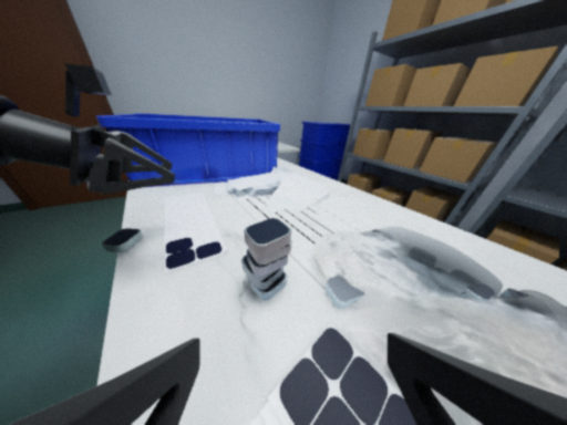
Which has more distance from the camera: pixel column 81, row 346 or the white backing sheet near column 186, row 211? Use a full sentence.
Seen from the camera, of the white backing sheet near column 186, row 211 and pixel column 81, row 346 the further one is pixel column 81, row 346.

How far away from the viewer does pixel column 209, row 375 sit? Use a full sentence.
Pixel column 209, row 375 is at a depth of 193 millimetres.

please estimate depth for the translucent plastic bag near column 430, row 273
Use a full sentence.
The z-distance from the camera to the translucent plastic bag near column 430, row 273 is 299 millimetres.

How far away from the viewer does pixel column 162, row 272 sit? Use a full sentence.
Pixel column 162, row 272 lies at roughly 309 millimetres from the camera.

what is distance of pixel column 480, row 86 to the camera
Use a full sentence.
Relative to the camera, pixel column 480, row 86 sits at a depth of 1131 millimetres.

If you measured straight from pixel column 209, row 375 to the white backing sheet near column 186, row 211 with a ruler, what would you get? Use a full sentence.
The distance of pixel column 209, row 375 from the white backing sheet near column 186, row 211 is about 407 millimetres.

